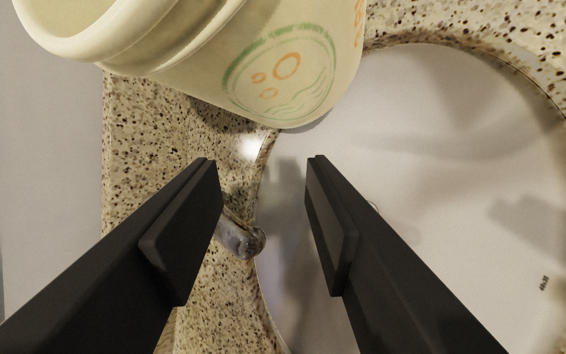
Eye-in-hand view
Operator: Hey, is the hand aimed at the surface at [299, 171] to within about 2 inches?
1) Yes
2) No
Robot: 2) No
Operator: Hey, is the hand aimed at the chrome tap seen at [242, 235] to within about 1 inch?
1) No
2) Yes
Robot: 1) No
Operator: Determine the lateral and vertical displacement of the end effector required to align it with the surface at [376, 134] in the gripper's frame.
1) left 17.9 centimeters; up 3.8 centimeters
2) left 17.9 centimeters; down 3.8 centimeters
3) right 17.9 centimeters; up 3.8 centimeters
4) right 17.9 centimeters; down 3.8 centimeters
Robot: 4) right 17.9 centimeters; down 3.8 centimeters
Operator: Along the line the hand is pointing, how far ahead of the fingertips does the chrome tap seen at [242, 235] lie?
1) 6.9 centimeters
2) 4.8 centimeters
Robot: 2) 4.8 centimeters
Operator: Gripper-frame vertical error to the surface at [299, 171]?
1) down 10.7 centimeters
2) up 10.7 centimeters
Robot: 1) down 10.7 centimeters
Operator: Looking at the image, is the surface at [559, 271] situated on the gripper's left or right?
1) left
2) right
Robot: 2) right
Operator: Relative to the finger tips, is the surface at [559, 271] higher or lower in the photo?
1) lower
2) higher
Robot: 1) lower
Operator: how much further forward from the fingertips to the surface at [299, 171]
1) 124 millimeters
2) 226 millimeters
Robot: 2) 226 millimeters
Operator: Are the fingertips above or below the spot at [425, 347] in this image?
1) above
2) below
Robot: 1) above
